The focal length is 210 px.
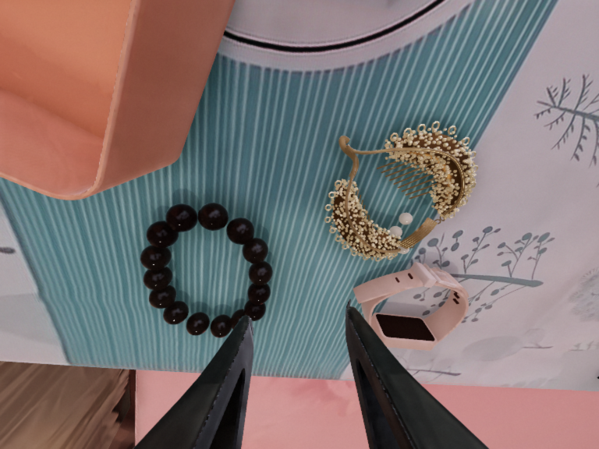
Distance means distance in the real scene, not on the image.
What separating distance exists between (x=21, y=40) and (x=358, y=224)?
0.16 meters

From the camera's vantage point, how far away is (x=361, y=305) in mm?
159

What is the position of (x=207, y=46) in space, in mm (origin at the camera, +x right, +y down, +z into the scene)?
(-34, -66, 77)

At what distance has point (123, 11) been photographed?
7.8cm

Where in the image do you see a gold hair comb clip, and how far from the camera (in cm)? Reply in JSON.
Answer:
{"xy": [425, 146], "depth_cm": 9.7}

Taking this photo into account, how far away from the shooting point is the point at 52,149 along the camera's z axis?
7.5 cm

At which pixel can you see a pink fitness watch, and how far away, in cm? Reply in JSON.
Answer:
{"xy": [388, 329], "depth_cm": 15.1}

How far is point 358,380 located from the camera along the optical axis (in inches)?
3.15

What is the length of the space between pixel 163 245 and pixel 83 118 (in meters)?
0.07

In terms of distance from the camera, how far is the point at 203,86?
9.0 centimetres

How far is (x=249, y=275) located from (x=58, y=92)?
12.0cm

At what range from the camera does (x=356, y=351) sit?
0.08 m

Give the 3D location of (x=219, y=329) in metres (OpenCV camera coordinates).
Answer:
(-0.056, 0.073, 0.145)

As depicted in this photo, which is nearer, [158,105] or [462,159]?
[158,105]

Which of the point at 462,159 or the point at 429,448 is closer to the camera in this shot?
the point at 429,448

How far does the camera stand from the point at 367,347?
69 mm

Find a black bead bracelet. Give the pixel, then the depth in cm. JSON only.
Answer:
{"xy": [174, 315], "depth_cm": 13.7}

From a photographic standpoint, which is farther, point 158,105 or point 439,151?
point 439,151

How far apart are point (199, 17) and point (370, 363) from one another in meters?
0.12

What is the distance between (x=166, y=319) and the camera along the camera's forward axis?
0.448 ft
